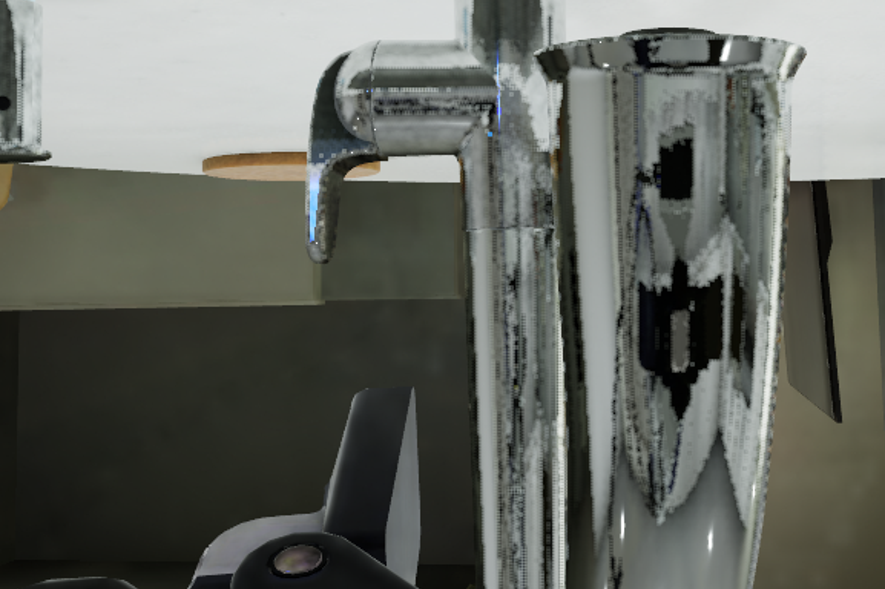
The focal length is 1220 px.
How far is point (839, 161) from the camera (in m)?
1.391
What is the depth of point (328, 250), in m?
0.450
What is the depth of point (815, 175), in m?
1.567
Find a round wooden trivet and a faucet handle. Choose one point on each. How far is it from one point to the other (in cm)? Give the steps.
Round wooden trivet: pixel (275, 171), depth ≈ 122.8 cm
Faucet handle: pixel (333, 146), depth ≈ 44.2 cm
Difference across the image ≈ 17.7 cm
Depth difference = 122.8 - 44.2 = 78.6 cm
Straight-line distance = √(difference across the image² + depth difference²) = √(17.7² + 78.6²) = 80.6 cm
